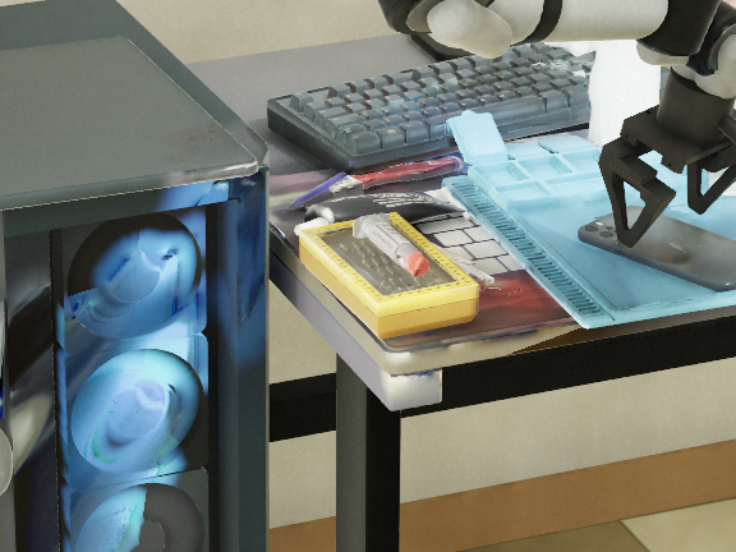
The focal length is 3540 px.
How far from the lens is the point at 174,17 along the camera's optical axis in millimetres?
3561

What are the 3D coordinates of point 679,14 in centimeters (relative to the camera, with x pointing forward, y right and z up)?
(264.3, 23.3, 19.5)

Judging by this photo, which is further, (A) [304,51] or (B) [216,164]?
(A) [304,51]

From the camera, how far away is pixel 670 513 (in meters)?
4.03

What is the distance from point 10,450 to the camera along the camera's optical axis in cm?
279.5

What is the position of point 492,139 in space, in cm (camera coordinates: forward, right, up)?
(301.5, 10.6, 11.6)

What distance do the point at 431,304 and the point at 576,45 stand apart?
1.371 ft

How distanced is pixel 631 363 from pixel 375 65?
400mm

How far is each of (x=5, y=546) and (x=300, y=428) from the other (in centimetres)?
47.5

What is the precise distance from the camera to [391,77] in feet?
10.19

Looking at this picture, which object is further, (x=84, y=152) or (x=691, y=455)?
(x=691, y=455)

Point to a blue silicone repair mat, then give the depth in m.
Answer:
(550, 201), 2.934 m

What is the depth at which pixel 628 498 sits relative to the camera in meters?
4.01

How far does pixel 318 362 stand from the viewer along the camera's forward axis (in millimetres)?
3789

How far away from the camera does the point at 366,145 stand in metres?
2.98

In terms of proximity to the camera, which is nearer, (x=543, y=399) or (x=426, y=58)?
(x=426, y=58)

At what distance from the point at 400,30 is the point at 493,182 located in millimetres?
535

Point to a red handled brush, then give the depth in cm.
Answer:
[391,175], 297.8 cm

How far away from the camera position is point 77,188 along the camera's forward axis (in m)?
2.69
